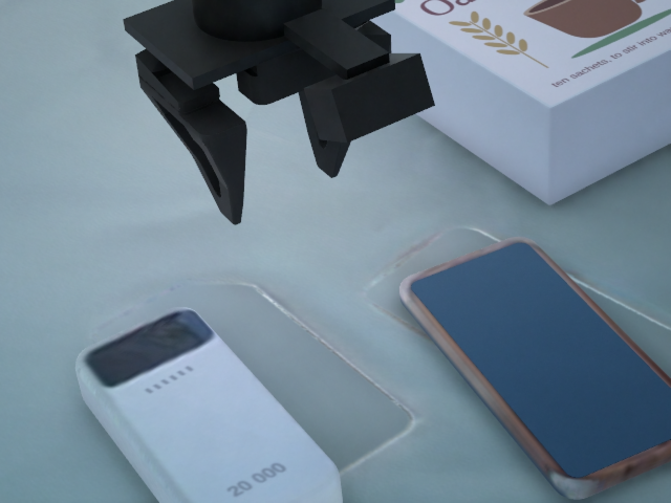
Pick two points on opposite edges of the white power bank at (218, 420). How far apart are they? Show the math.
Real span: about 7.3 cm
Endpoints: (147, 486), (260, 382)
Span in the image = sqrt((260 - 147)^2 + (486 - 382)^2) = 154 px
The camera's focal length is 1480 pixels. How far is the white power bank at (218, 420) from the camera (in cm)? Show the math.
Distance = focal length * real span / span in the image = 1480 * 7.3 / 154 = 70.2 cm
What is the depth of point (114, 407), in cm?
71.0
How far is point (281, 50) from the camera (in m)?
0.631
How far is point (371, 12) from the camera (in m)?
0.647
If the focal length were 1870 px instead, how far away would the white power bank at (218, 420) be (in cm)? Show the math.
Distance = focal length * real span / span in the image = 1870 * 7.3 / 154 = 88.6 cm
